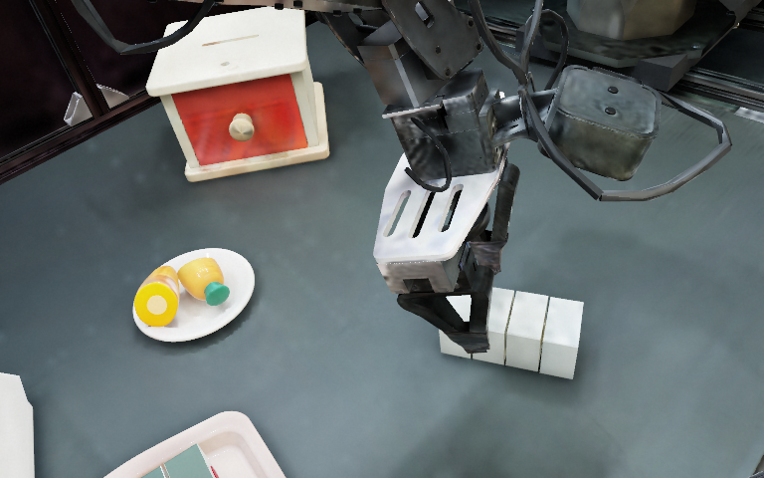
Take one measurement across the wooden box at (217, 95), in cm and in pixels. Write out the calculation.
Real span ≈ 15.7 cm
Edges: (164, 105), (313, 79)
Apparent span = √((313 − 164)² + (105 − 79)²) = 151 px
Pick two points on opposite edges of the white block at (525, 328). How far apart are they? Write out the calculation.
Real span ≈ 5.1 cm
Edges: (519, 368), (532, 293)
Apparent span = √((532 − 519)² + (368 − 293)²) = 76 px
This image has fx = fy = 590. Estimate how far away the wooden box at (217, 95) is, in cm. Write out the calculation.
Distance from the camera = focal length × real span ÷ apparent span = 590 × 15.7 ÷ 151 = 61.3 cm
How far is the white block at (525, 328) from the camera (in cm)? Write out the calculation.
Distance from the camera = focal length × real span ÷ apparent span = 590 × 5.1 ÷ 76 = 39.6 cm
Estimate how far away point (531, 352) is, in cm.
39.1
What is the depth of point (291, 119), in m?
0.59
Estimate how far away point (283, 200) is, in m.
0.58
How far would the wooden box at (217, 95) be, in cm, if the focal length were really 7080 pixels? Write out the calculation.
Distance from the camera = focal length × real span ÷ apparent span = 7080 × 15.7 ÷ 151 = 736.1 cm
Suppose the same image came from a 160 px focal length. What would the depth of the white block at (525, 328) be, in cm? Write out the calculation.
Distance from the camera = focal length × real span ÷ apparent span = 160 × 5.1 ÷ 76 = 10.7 cm
